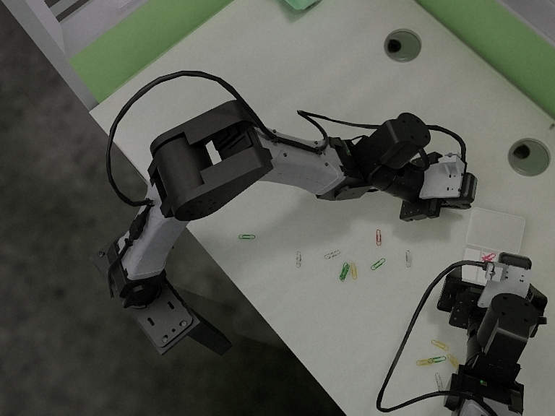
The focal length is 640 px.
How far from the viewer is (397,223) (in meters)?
1.05

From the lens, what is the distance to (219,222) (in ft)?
3.54

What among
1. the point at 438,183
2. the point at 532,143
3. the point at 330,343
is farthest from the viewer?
the point at 532,143

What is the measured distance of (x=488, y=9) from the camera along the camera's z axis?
103.4cm

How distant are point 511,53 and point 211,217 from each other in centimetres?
57.5

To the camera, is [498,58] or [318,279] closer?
[318,279]

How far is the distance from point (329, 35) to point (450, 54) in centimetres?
22.2

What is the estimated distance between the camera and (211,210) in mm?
740

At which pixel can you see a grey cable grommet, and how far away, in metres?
[408, 49], 1.151 metres

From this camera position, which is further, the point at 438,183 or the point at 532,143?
the point at 532,143

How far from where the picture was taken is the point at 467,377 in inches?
30.17

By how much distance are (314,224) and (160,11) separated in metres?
0.46

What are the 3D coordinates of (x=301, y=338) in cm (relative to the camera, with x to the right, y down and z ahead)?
(3.8, 20.6, 100.2)

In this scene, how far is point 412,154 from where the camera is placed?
2.882 ft

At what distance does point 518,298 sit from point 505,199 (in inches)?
11.88

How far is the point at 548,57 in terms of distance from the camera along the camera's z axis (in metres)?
1.00

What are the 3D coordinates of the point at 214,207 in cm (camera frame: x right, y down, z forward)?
(-7.2, 0.0, 73.6)

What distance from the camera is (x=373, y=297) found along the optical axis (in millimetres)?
1013
